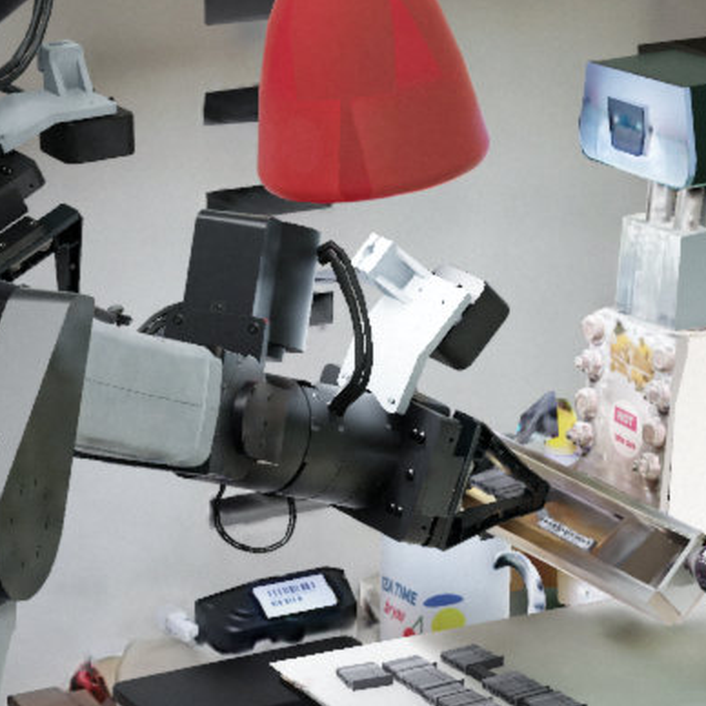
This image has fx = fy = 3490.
1. In terms of distance from the camera, does the spot at pixel (242,432) exceed the black barcode box at (286,617)? True or false?
False.
2. In terms of distance from the camera, does the spot at pixel (186,623) exceed the spot at pixel (202,455)? True or false?
True.
3. Please report the distance between the lens and the spot at pixel (164,366). Reply in plain English.
The camera sees the spot at pixel (164,366) at a depth of 151cm.
4. Could you tell me how far apart the black barcode box at (286,617) and the spot at pixel (202,455) really are? Reply in plain English.
The actual distance between the black barcode box at (286,617) and the spot at pixel (202,455) is close to 66cm.
5. From where this photo was taken, how far away is the spot at pixel (292,501)? Reply in plain English.
Measured from the camera, the spot at pixel (292,501) is 171cm away.
6. How far is the spot at pixel (292,501) from the spot at pixel (290,443)? Reply in plain English.
The distance of the spot at pixel (292,501) from the spot at pixel (290,443) is about 6cm.
